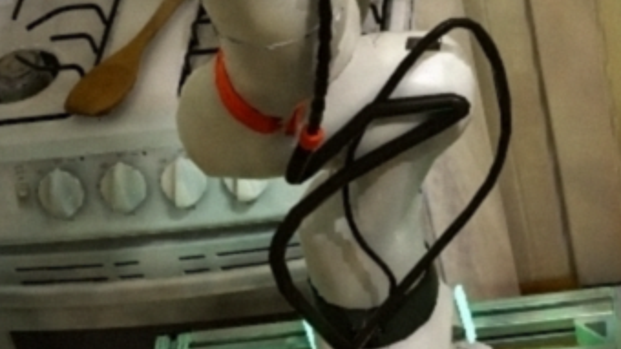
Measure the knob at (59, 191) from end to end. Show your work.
True span ~ 5.0 cm
Edge pixels: (47, 175), (74, 211)
Span in pixels = sqrt((74 - 47)**2 + (211 - 175)**2) = 45 px
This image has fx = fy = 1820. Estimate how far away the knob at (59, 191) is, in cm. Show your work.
Distance from the camera = focal length * true span / span in pixels = 1820 * 5.0 / 45 = 202.2 cm
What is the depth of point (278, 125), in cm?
146.3
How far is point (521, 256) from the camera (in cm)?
293.5
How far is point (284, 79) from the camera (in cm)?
140.0
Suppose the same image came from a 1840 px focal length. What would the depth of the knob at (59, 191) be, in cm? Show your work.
Distance from the camera = focal length * true span / span in pixels = 1840 * 5.0 / 45 = 204.4 cm
